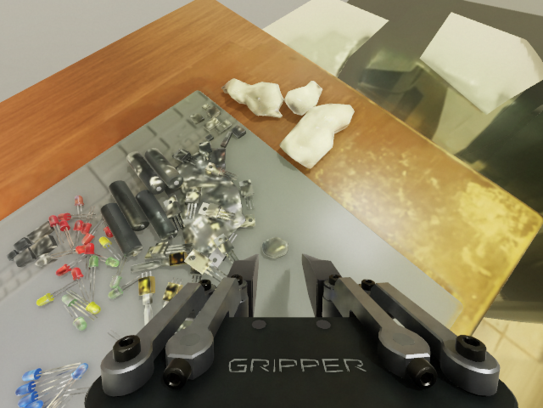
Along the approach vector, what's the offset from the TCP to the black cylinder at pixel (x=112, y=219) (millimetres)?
~19 mm
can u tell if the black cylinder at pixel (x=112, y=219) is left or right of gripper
left
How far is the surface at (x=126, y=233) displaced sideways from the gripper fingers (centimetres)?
11.7 cm to the left
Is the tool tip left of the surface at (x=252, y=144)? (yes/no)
no
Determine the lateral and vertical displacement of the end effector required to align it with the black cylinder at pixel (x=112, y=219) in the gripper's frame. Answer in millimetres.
130 mm to the left, then 22 mm up
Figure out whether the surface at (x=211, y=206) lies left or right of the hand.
left
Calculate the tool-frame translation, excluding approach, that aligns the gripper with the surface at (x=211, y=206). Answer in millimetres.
53 mm to the left, then 32 mm up
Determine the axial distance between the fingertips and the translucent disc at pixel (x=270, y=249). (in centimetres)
~1.6 cm
